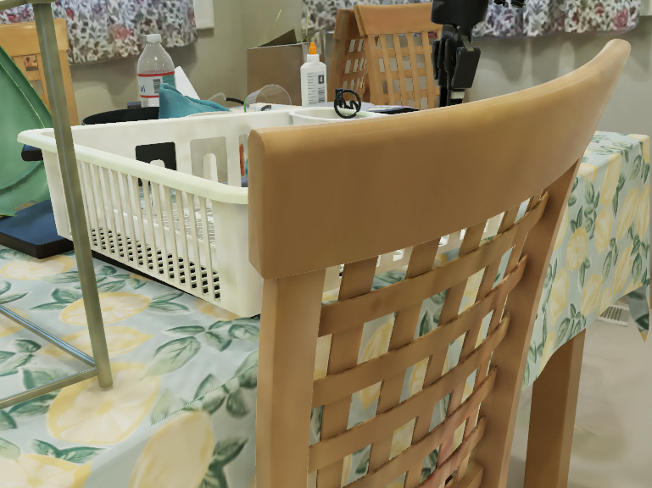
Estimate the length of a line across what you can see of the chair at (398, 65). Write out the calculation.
True size ≈ 29.0 cm
Edges: (397, 4), (400, 100)
Size in pixels = √((400 - 397)² + (100 - 4)²) = 96 px
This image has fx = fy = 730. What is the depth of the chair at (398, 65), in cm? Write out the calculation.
Depth = focal length · true size / size in pixels = 730 · 29.0 / 96 = 220.5 cm
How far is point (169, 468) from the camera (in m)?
0.497
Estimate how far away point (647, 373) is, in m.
1.968
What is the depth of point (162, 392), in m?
0.523
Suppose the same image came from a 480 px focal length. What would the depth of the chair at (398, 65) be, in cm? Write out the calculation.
Depth = focal length · true size / size in pixels = 480 · 29.0 / 96 = 145.0 cm
